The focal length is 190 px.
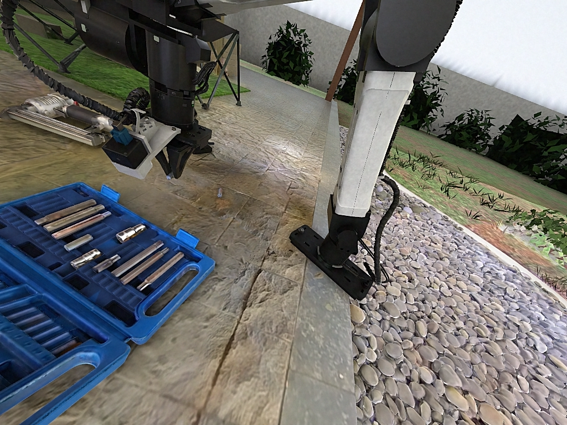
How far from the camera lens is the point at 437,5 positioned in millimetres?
163

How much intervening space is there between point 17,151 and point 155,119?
41.5cm

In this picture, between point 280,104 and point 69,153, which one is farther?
point 280,104

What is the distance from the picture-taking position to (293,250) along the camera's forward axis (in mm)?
436

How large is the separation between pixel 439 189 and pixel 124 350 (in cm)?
205.8

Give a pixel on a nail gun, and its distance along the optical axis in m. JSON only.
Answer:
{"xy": [45, 112], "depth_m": 0.504}

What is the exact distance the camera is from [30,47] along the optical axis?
0.91 meters

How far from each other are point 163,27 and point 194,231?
0.31 metres

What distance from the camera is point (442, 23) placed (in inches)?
6.64

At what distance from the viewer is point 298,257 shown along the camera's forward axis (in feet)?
1.39

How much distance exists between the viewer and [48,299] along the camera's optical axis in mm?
222

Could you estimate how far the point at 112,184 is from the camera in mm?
419

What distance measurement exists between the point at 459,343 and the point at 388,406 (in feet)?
0.96

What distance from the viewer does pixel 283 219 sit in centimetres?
50.8

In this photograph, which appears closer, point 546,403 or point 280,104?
point 546,403

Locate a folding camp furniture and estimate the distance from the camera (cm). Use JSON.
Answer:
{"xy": [214, 30], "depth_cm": 97.6}

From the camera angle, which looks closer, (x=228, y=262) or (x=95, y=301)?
(x=95, y=301)

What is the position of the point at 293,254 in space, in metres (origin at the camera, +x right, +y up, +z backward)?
(0.023, -0.094, -0.426)

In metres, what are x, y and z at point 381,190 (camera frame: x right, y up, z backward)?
(0.576, 0.131, -1.111)
